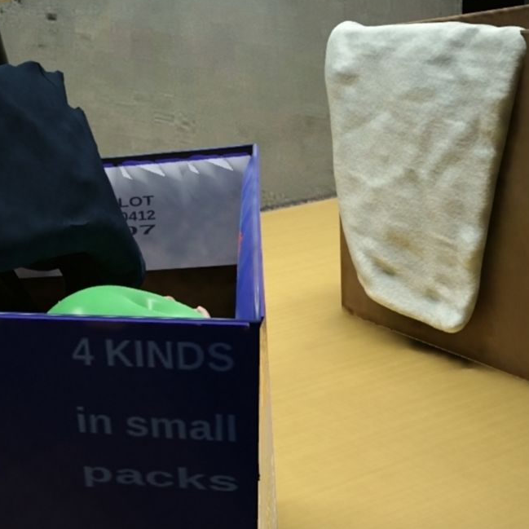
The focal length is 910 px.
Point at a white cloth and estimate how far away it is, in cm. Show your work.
Location: (390, 116)
Edge pixels: (376, 301), (431, 23)
Size in the image = sqrt((431 - 376)^2 + (301 - 23)^2) = 283 px
Real size: about 23.0 cm
Distance = focal length * real size / size in the image = 910 * 23.0 / 283 = 74.0 cm
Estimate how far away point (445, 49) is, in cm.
69.2
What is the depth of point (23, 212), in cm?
31.3
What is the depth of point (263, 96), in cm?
124.9
